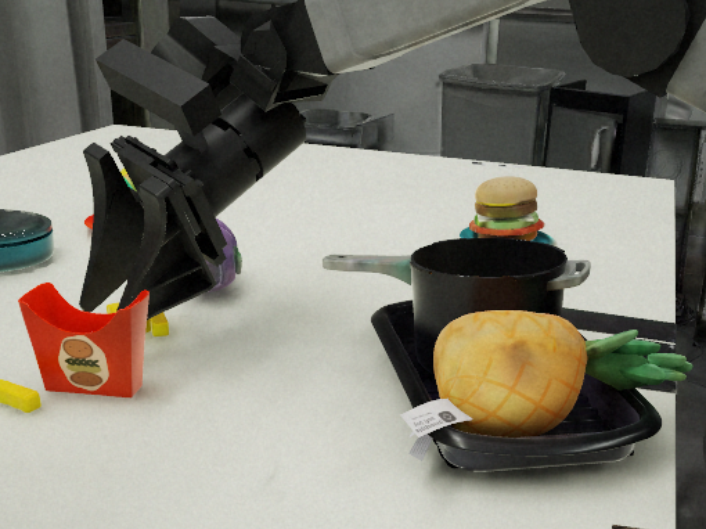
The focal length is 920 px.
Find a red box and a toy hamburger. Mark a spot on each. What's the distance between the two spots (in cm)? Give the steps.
Red box: at (76, 334), depth ≈ 59.6 cm
Toy hamburger: at (525, 189), depth ≈ 96.6 cm
Offset in the image plane ≈ 35.9 cm
Depth offset = 96.6 - 59.6 = 37.0 cm
Distance = sqrt(offset in the image plane^2 + depth offset^2) = sqrt(35.9^2 + 37.0^2) = 51.6 cm
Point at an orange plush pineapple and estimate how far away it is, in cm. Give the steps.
Position in the image: (541, 357)
Edge pixels: (529, 311), (554, 427)
Size in pixels = sqrt((554 - 529)^2 + (427 - 311)^2) = 119 px
Real size ≈ 7.3 cm
Distance = focal length * real size / size in pixels = 920 * 7.3 / 119 = 56.4 cm
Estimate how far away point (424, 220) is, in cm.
108.2
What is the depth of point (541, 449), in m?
0.528
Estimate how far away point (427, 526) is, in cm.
50.1
